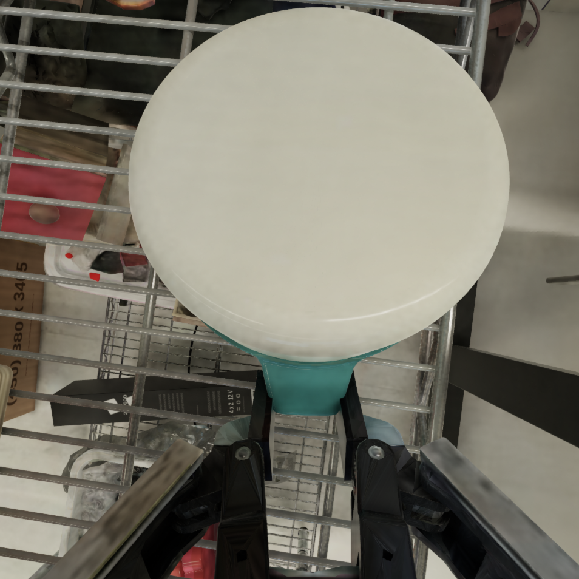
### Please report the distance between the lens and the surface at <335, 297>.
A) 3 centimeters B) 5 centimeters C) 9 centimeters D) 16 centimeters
C

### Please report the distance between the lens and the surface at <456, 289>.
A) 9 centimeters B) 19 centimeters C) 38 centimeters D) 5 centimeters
A

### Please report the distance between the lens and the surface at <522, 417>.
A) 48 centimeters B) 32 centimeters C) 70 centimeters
A

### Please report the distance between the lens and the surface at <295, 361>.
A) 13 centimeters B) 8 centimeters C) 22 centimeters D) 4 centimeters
A

